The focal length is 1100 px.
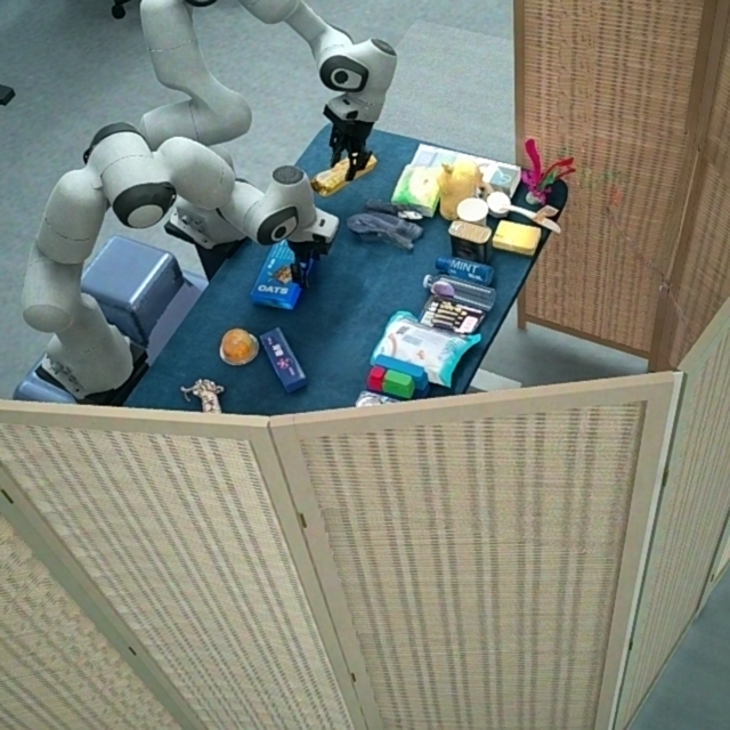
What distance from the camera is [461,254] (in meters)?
2.627

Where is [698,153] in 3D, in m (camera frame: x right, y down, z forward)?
(0.763, -0.484, 2.520)

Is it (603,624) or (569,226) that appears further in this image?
(569,226)

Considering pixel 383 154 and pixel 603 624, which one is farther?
pixel 383 154

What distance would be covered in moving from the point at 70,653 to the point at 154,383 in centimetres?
71.7

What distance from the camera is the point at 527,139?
2.756m

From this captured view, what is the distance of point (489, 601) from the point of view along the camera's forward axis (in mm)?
1761

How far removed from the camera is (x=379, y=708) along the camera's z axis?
7.048 feet

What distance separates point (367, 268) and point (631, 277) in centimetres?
78.4

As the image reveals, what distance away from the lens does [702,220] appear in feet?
8.726

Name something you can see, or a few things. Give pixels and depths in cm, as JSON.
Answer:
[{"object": "white utensil", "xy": [496, 208], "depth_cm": 266.8}, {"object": "dark blue box", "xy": [283, 357], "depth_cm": 250.3}, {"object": "yellow block", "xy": [521, 241], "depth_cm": 261.2}, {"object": "colourful toy building blocks", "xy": [403, 373], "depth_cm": 237.6}, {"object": "gold snack packet", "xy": [338, 175], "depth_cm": 270.0}]

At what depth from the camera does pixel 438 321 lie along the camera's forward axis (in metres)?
2.517

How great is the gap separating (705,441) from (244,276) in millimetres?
1369

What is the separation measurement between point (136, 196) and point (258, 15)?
0.618m

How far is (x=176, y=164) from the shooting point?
208.3 cm

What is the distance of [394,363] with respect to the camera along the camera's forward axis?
2.394 meters

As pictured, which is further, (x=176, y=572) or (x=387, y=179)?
(x=387, y=179)

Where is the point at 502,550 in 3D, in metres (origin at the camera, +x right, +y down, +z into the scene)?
(0.201, 0.271, 1.611)
